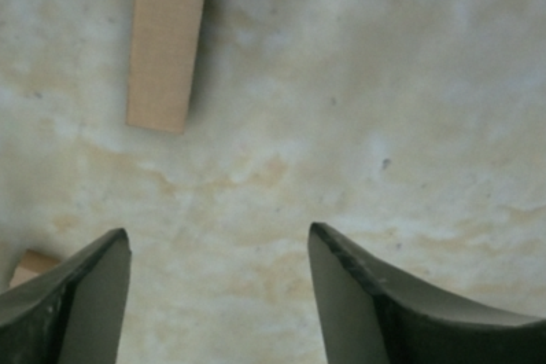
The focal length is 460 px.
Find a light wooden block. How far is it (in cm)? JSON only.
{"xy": [162, 24], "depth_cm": 17.7}
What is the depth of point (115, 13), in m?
0.189
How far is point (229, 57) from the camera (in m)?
0.200
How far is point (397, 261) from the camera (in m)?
0.269
